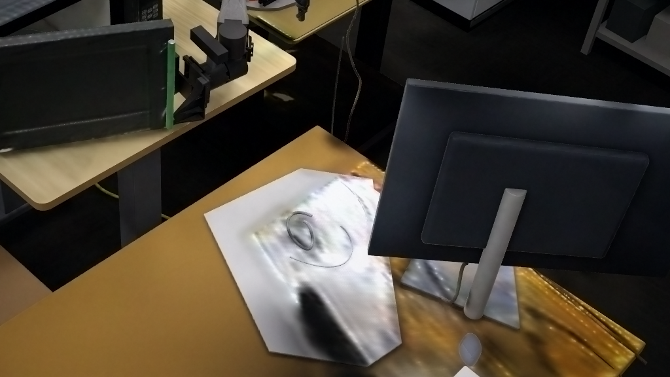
Operator: If I'm looking through this camera, how far away is the papers at x=279, y=234?
Robot: 1.95 m.
Operator: If I'm looking through this camera, how far away is the surface at x=619, y=203?
Robot: 1.66 m.
Operator: If I'm looking through this camera, how far away is the surface at x=14, y=354?
Robot: 1.69 m.
Operator: If I'm looking through this camera, how far away is the surface at x=402, y=80?
Robot: 3.61 m.
Operator: If I'm looking through this camera, how far away is the surface at x=233, y=311?
Robot: 1.81 m.
Operator: If I'm looking through this camera, how far away is the surface at x=1, y=156?
Robot: 1.88 m.
